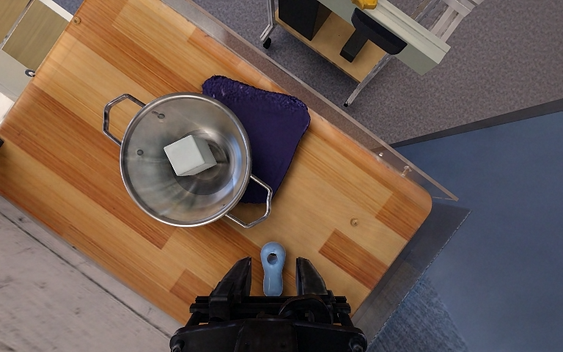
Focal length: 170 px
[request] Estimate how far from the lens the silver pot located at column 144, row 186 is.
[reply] About 131 mm.
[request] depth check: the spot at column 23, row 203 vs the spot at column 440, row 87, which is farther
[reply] The spot at column 440, row 87.
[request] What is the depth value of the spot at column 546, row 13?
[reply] About 736 mm.
